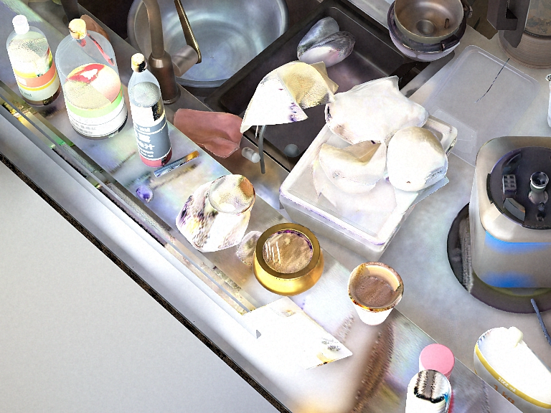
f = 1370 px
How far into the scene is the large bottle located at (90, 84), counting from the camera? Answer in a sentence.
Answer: The depth is 2.25 m.
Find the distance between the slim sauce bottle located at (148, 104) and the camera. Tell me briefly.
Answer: About 2.20 m.
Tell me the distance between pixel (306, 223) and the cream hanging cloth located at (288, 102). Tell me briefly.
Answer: Estimated: 0.23 m.
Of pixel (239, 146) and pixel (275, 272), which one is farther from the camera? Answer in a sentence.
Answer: I'd go with pixel (239, 146).
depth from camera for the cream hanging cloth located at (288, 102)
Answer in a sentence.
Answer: The camera is 2.29 m from the cream hanging cloth located at (288, 102).
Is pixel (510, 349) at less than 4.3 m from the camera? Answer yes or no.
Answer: Yes.
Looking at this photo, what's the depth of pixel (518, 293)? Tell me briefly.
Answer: Around 2.33 m.
